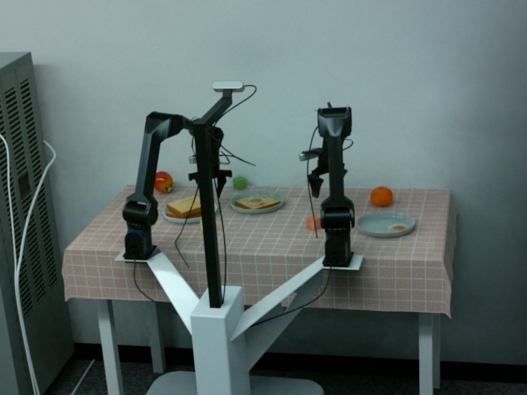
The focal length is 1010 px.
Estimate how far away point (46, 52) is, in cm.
357.8
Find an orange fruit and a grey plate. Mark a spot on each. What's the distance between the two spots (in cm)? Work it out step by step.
Orange fruit: pixel (385, 199), depth: about 329.9 cm
Grey plate: pixel (369, 220), depth: about 320.3 cm
Offset in the image plane: about 9.2 cm
Depth offset = 329.9 - 320.3 = 9.6 cm
Straight-line distance = sqrt(offset in the image plane^2 + depth offset^2) = sqrt(9.2^2 + 9.6^2) = 13.3 cm
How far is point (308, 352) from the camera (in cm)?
379.1
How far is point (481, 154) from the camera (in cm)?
338.1
